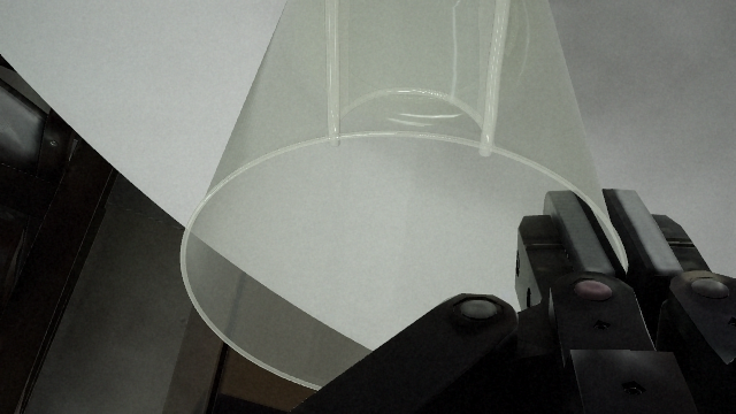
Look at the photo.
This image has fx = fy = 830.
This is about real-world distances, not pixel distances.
| est. distance the spot at pixel (146,140) to the spot at pixel (54,328) | 33.6 in |
| range to the spot at pixel (158,289) | 50.7 in |
| the spot at pixel (120,299) depth from viewpoint | 49.2 in |
| depth to the spot at pixel (54,328) | 41.7 in |
| more distant of the spot at pixel (146,140) / the spot at pixel (597,389) | The spot at pixel (146,140) |
| depth reading for the spot at pixel (613,406) | 3.6 in |
